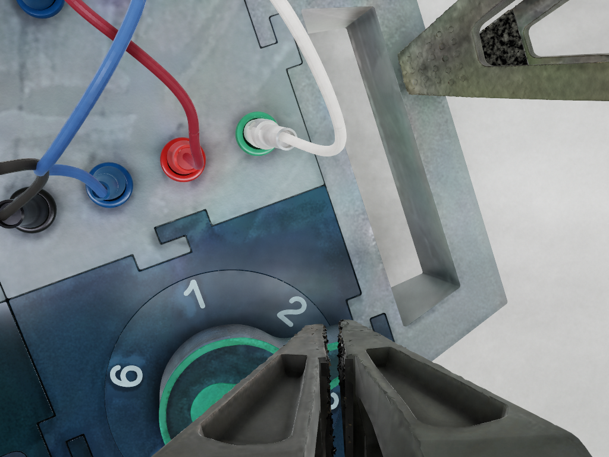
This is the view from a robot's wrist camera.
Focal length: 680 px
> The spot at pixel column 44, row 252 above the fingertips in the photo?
Yes.
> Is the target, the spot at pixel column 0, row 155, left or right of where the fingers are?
Confirmed: left.
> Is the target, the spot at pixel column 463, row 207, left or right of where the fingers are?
Confirmed: right.
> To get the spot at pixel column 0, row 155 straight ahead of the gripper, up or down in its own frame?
The gripper should go up.
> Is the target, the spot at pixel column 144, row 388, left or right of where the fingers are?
Confirmed: left.
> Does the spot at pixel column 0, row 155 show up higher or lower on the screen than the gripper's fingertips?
In the picture, the spot at pixel column 0, row 155 appears higher than the gripper's fingertips.
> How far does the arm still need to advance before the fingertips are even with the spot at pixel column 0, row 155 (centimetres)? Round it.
7 cm forward.
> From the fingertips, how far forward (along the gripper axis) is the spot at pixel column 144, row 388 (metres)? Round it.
0.05 m in the pointing direction.
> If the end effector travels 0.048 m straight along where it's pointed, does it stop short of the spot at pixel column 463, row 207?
Yes
